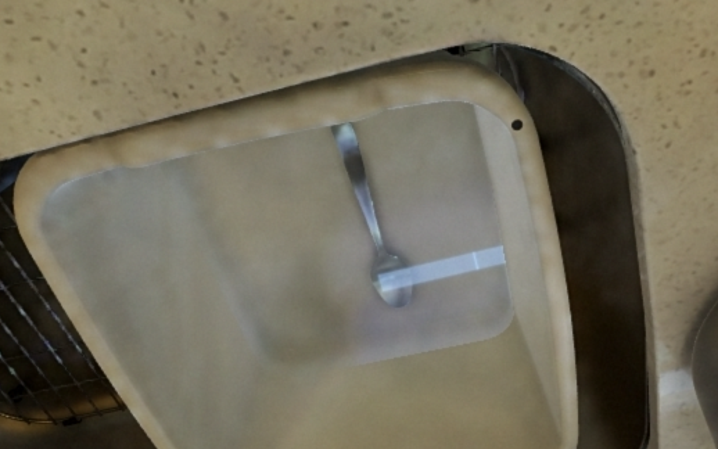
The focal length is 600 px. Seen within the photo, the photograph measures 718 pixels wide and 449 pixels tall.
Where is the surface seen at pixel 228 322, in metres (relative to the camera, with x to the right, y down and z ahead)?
(-0.118, 0.090, 0.580)

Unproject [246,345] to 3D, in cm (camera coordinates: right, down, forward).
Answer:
(-10.5, 11.7, 60.6)

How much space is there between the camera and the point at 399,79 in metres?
0.309

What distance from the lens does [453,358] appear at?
59.3 centimetres

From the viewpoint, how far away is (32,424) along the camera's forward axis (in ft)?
2.460

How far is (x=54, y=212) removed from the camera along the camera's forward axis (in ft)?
1.265

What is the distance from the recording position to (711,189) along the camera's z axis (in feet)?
0.972

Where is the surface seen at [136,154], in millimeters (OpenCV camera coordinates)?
(-115, -38, 331)

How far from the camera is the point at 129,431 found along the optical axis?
2.345 ft

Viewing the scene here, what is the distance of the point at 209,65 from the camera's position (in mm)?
277

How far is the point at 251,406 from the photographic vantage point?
0.593 meters

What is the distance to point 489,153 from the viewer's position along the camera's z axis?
1.556 feet
